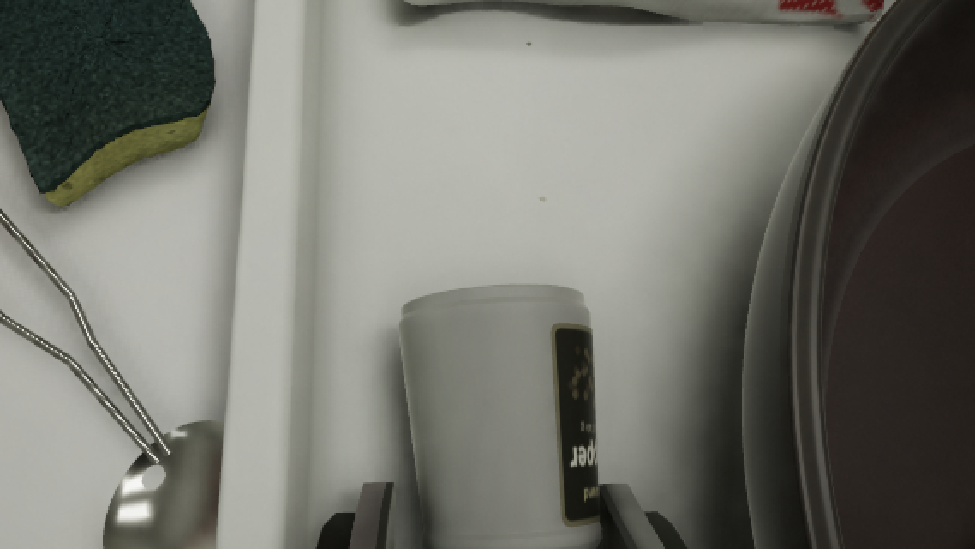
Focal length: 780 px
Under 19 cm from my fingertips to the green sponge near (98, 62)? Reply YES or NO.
YES
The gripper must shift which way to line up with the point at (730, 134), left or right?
My answer: right.
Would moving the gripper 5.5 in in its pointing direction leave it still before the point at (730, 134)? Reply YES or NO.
NO
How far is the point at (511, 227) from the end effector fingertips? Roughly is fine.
3 in, roughly.
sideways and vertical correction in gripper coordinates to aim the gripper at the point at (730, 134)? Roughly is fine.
Move the gripper 3 in right and 3 in up.
